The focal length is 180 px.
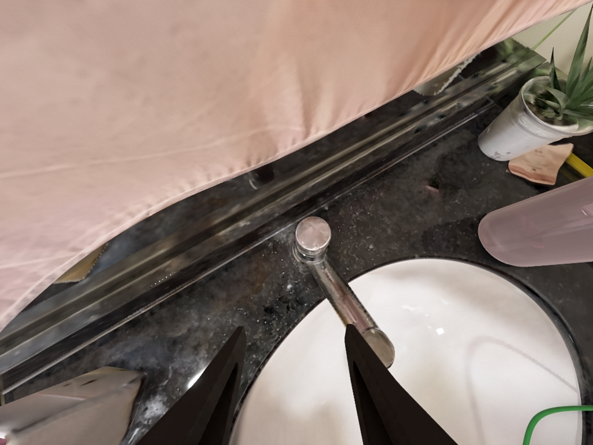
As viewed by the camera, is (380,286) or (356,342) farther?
(380,286)

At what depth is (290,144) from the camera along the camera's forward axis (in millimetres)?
113

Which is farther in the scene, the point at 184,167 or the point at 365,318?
the point at 365,318

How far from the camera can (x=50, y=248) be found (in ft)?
0.272

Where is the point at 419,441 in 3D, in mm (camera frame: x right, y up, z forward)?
(31, -56, 46)

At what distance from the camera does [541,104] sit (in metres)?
0.221

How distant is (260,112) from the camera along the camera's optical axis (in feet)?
0.279

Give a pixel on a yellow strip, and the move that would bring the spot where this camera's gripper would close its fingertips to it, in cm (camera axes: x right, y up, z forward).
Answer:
(570, 159), offset (39.5, 15.1, 16.1)

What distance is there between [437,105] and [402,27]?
0.625 feet

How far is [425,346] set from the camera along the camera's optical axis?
31.8 centimetres

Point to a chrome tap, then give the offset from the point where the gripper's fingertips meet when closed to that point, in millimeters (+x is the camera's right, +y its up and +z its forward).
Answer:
(319, 230), offset (20, 54, 56)

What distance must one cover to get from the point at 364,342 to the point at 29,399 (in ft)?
0.832

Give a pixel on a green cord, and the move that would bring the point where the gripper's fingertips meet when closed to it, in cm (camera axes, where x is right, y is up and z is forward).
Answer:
[540, 415], offset (24.3, -13.1, 8.0)

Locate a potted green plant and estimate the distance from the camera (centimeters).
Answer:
[537, 119], 20.3 centimeters

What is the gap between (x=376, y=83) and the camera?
106mm

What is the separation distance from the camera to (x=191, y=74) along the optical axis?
0.061 m

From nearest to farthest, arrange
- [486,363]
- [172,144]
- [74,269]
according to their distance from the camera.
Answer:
1. [172,144]
2. [74,269]
3. [486,363]

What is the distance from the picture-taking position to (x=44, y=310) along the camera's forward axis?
142 millimetres

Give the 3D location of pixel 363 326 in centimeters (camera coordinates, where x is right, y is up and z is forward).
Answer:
(5.5, -8.5, 14.7)

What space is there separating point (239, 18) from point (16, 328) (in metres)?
0.265

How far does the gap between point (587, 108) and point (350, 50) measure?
1.022 feet
